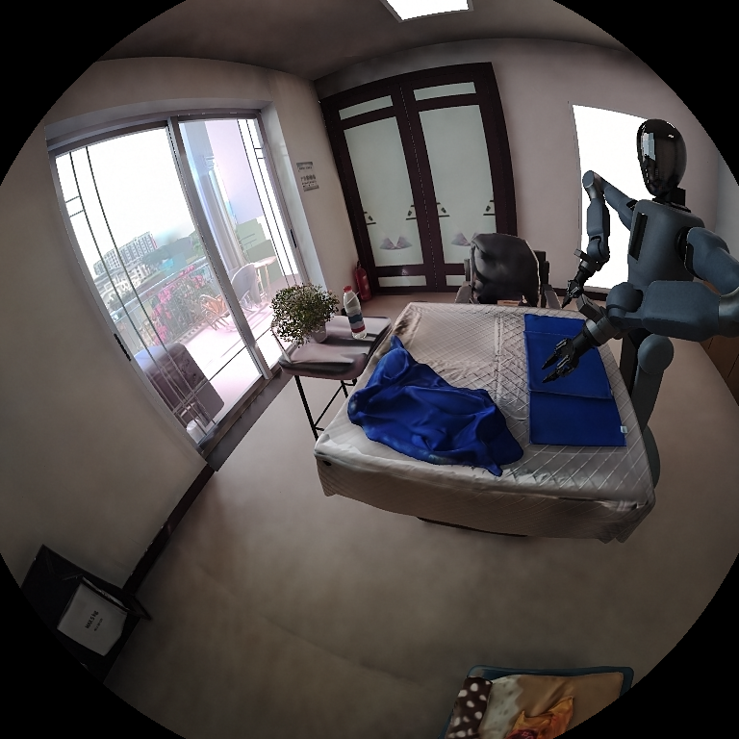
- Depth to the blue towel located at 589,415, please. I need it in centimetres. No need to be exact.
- 62 cm
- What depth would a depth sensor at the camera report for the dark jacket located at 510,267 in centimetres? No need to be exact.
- 142 cm
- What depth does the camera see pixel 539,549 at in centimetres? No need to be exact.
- 93 cm
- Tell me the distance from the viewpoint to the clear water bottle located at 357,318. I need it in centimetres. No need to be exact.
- 115 cm
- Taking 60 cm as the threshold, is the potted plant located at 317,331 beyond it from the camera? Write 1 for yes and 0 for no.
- 1
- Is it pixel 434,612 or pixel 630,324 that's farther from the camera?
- Pixel 434,612
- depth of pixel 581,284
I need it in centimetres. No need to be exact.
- 88 cm
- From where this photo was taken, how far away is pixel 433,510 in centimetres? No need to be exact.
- 70 cm
